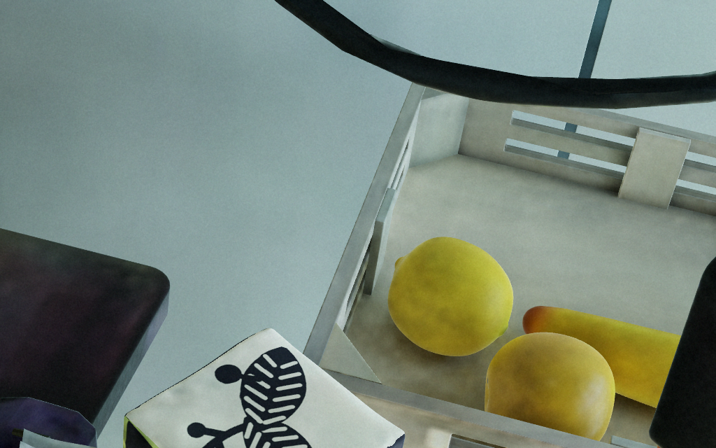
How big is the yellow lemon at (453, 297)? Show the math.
Real size ~ 6.1 cm
Edge pixels: (390, 283), (511, 310)
Size in pixels = sqrt((511 - 390)**2 + (310 - 283)**2) = 124 px
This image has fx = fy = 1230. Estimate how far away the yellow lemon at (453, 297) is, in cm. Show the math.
Distance from the camera = focal length * real size / size in pixels = 1230 * 6.1 / 124 = 60.5 cm
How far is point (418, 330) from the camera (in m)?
0.600
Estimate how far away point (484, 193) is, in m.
0.740
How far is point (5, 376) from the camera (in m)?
0.635
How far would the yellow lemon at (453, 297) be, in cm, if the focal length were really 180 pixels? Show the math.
Distance from the camera = focal length * real size / size in pixels = 180 * 6.1 / 124 = 8.9 cm
